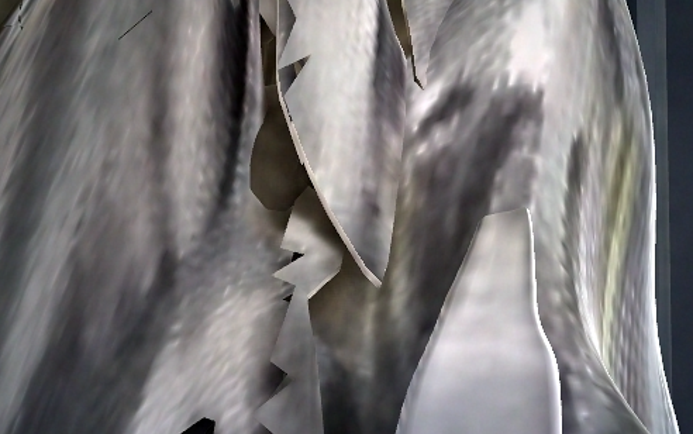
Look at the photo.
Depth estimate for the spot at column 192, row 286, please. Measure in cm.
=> Estimated at 12.9 cm.
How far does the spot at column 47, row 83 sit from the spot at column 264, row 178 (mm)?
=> roughly 70 mm
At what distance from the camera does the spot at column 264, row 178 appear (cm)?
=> About 14.8 cm from the camera.
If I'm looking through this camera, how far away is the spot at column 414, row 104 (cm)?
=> About 13.1 cm.
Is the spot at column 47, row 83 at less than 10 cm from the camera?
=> no
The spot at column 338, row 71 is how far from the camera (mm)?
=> 122 mm or so.
